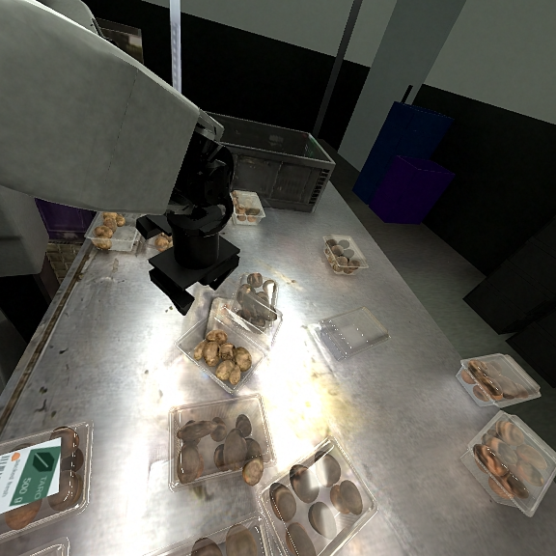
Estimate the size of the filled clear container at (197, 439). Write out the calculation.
Actual size ≈ 16.1 cm
Opposite edges: (168, 446), (272, 438)
Size in the image = sqrt((272 - 168)^2 + (446 - 438)^2) = 104 px
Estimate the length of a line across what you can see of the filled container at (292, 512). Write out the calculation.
Actual size ≈ 15.4 cm
Opposite edges: (273, 539), (359, 475)
Size in the image = sqrt((359 - 273)^2 + (539 - 475)^2) = 107 px
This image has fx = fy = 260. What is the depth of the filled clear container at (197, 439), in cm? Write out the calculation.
Distance from the camera = focal length * actual size / size in the image = 260 * 16.1 / 104 = 40.2 cm
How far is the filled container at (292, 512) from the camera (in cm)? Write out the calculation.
Distance from the camera = focal length * actual size / size in the image = 260 * 15.4 / 107 = 37.4 cm
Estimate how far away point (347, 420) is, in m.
0.538
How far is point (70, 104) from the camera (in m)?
0.129
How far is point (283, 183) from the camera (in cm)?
106.8
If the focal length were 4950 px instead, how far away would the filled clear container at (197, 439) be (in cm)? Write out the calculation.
Distance from the camera = focal length * actual size / size in the image = 4950 * 16.1 / 104 = 766.3 cm
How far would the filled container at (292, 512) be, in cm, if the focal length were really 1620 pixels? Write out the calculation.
Distance from the camera = focal length * actual size / size in the image = 1620 * 15.4 / 107 = 233.2 cm
